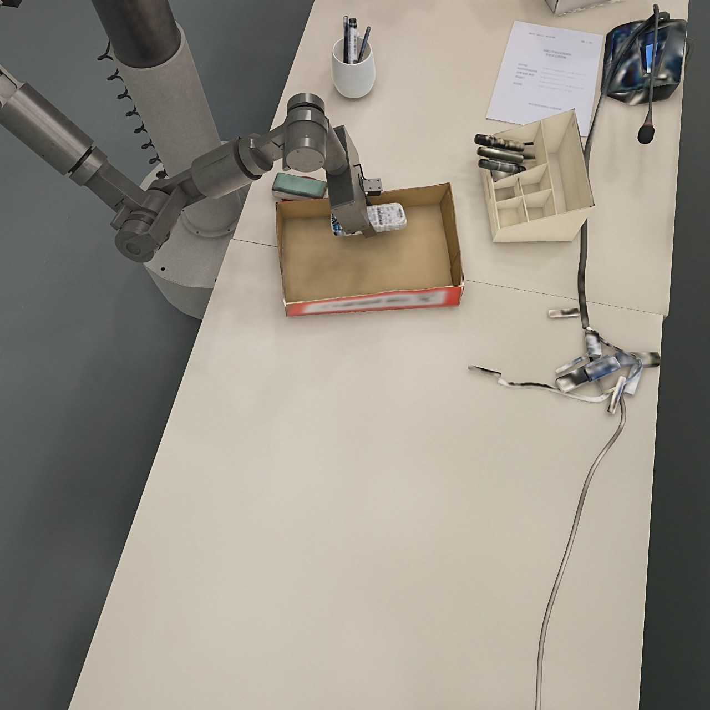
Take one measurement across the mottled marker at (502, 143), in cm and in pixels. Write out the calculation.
Physical span ≈ 10.7 cm
Edges: (474, 138), (524, 147)
Span in the image = √((524 - 474)² + (147 - 138)²) = 51 px
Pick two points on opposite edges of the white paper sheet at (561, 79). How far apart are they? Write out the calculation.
Physical span ≈ 20.9 cm
Edges: (500, 68), (595, 86)
Span in the image = √((595 - 500)² + (86 - 68)²) = 97 px
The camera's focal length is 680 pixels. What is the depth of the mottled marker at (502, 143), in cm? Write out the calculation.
Depth = focal length · physical span / span in the image = 680 · 10.7 / 51 = 142.7 cm
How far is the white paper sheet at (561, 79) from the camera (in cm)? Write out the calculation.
Depth = focal length · physical span / span in the image = 680 · 20.9 / 97 = 146.5 cm
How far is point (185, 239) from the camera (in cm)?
194.8
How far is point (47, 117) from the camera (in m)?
1.01
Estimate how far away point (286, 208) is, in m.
1.34
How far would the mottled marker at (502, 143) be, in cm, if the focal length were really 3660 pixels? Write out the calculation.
Depth = focal length · physical span / span in the image = 3660 · 10.7 / 51 = 767.9 cm
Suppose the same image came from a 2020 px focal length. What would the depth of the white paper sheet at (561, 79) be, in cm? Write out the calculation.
Depth = focal length · physical span / span in the image = 2020 · 20.9 / 97 = 435.2 cm
